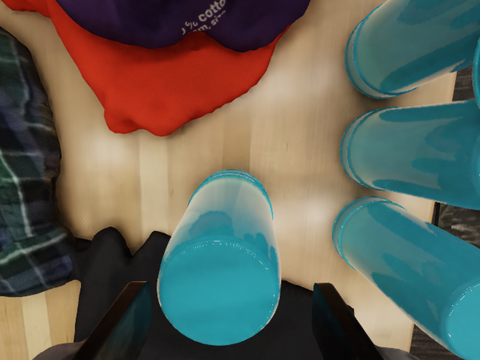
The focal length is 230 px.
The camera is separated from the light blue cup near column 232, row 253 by 94 millimeters.
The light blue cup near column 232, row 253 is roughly 50 millimeters across.
